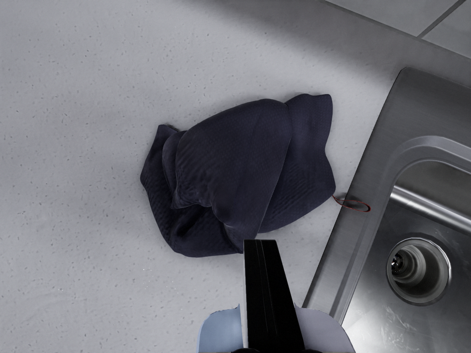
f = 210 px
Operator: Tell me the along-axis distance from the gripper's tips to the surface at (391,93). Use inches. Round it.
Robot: To be level with the surface at (391,93), the gripper must still advance 8 in.
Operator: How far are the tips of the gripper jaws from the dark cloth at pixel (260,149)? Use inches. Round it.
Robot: Measured from the fingertips, the dark cloth at pixel (260,149) is 5 in away.
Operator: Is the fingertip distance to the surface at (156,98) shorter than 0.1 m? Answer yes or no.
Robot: No.
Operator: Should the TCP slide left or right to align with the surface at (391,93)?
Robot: To reach the surface at (391,93), the hand has to go right.
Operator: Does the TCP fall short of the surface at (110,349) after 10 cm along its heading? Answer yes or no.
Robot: No.
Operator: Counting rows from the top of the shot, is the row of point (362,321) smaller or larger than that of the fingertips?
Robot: The row number is larger for point (362,321).
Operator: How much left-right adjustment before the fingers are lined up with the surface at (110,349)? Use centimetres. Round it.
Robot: The lateral shift required before the jaws line up with the surface at (110,349) is 15 cm to the left.
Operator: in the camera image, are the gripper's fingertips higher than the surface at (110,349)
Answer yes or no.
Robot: Yes.
